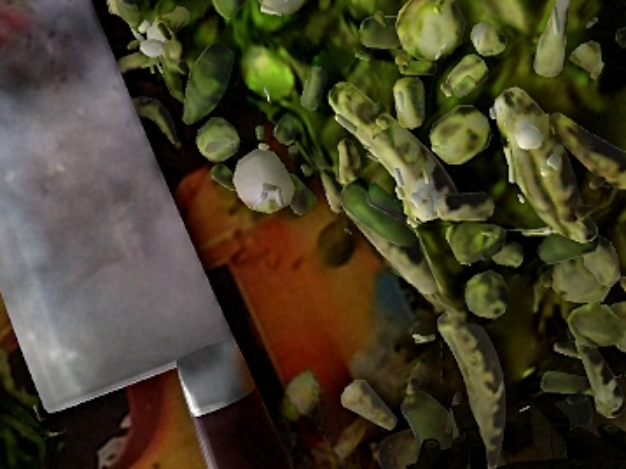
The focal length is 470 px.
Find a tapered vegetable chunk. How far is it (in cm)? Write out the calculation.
Position in the image: (361, 391)
Edges: (348, 385), (384, 428)
Span in pixels = √((384 − 348)² + (428 − 385)²) = 56 px
True span ≈ 2.6 cm
Distance from the camera = focal length × true span ÷ span in pixels = 470 × 2.6 ÷ 56 = 21.8 cm
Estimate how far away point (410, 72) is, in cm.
16.2
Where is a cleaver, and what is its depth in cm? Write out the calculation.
Position in the image: (34, 58)
Edges: (31, 373), (215, 294)
Span in pixels = √((215 − 31)² + (373 − 294)²) = 200 px
True span ≈ 8.9 cm
Distance from the camera = focal length × true span ÷ span in pixels = 470 × 8.9 ÷ 200 = 20.9 cm
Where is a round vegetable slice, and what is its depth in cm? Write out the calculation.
Position in the image: (277, 188)
Edges: (243, 157), (283, 207)
Span in pixels = √((283 − 243)² + (207 − 157)²) = 64 px
True span ≈ 2.8 cm
Distance from the camera = focal length × true span ÷ span in pixels = 470 × 2.8 ÷ 64 = 20.6 cm
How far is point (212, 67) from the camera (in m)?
0.19
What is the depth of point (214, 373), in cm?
19.5
